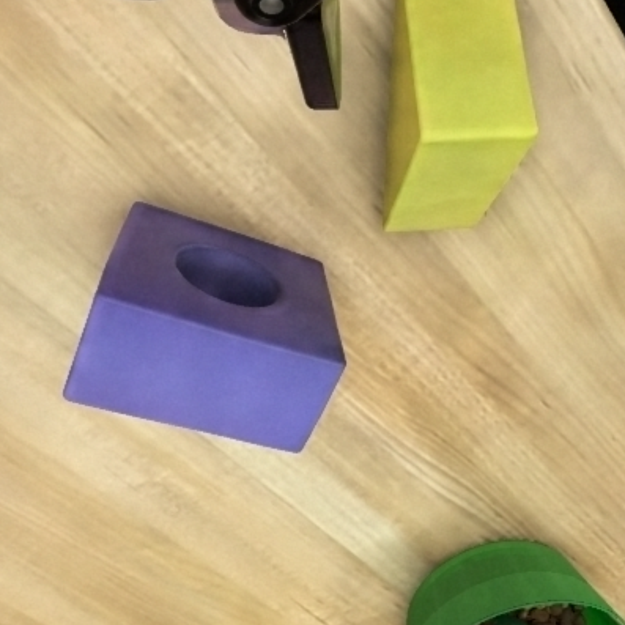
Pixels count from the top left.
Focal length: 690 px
Out of the yellow triangle block located at (460,48) and the purple block located at (225,298), which one is the farther away? -> The purple block, it's more distant.
Out of point (428,293) and point (218,408), which one is the farther away? -> Point (428,293), it's more distant.
Out of point (82,468) and point (399,18), which one is the farther away? -> Point (82,468), it's more distant.
Say whether point (90,90) is located less than 400mm from the camera that shot this. (yes/no) -> yes
How far does point (131,73) lie from the point of view of this shot? -> Its depth is about 237mm.
Distance of point (265,150) from the lens? -> It's roughly 255mm from the lens.
What's the length of the vector from the yellow triangle block located at (460,48) to the purple block located at (225,298)? -> 120mm
